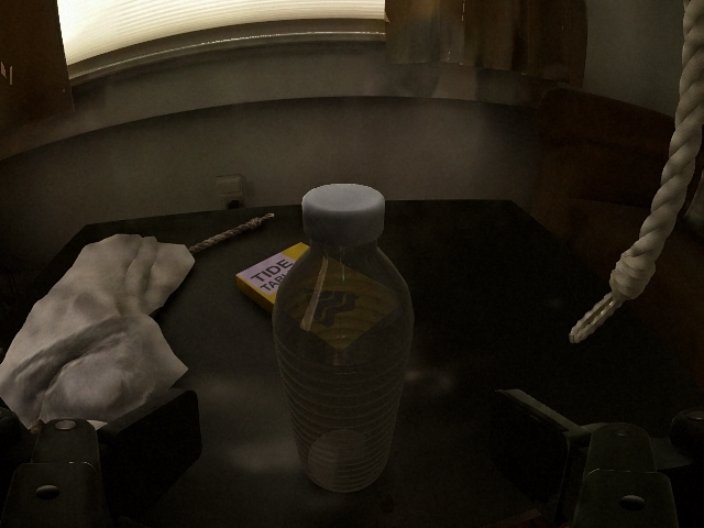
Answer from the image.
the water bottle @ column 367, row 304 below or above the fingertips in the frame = above
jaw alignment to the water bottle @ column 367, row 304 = 1 cm to the right / 3 cm up
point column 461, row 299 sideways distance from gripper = 13 cm to the right
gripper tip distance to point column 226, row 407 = 21 cm
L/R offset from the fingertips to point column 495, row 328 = 16 cm to the right
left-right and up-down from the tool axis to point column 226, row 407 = 11 cm to the left / 6 cm down
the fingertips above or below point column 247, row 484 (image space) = above
